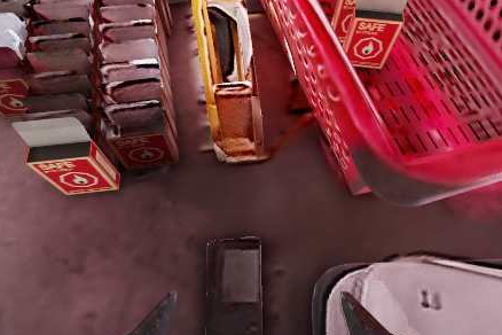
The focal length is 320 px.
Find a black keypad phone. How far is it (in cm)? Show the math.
Location: (243, 257)
Edges: (206, 310), (262, 310)
Apparent span = 262 - 206 = 56 px
True span ≈ 5.1 cm
Distance from the camera = focal length × true span / apparent span = 320 × 5.1 / 56 = 29.1 cm
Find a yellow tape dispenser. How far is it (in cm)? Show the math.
Location: (233, 106)
Edges: (201, 73), (254, 65)
Apparent span = √((254 - 201)² + (73 - 65)²) = 54 px
True span ≈ 5.6 cm
Distance from the camera = focal length × true span / apparent span = 320 × 5.6 / 54 = 33.2 cm
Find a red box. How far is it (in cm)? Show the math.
Location: (379, 14)
Edges: (352, 16), (399, 31)
Apparent span = √((399 - 352)² + (31 - 16)²) = 49 px
True span ≈ 6.2 cm
Distance from the camera = focal length × true span / apparent span = 320 × 6.2 / 49 = 40.5 cm
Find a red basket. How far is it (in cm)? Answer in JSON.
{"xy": [315, 68], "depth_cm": 23.2}
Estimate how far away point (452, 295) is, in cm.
28.7
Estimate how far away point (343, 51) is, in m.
0.221
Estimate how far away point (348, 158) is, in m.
0.318
